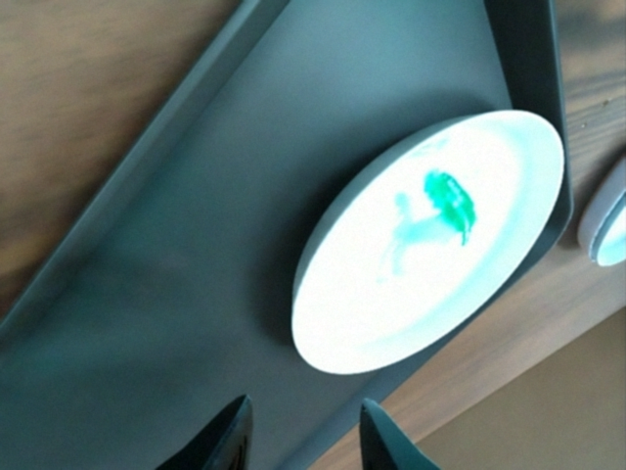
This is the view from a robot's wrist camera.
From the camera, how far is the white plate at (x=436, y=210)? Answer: around 7 in
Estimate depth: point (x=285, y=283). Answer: around 7 in
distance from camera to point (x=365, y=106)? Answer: around 5 in
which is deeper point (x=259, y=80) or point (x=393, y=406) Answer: point (x=393, y=406)
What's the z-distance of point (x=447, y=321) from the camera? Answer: around 10 in
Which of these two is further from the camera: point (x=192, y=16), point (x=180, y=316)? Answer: point (x=180, y=316)
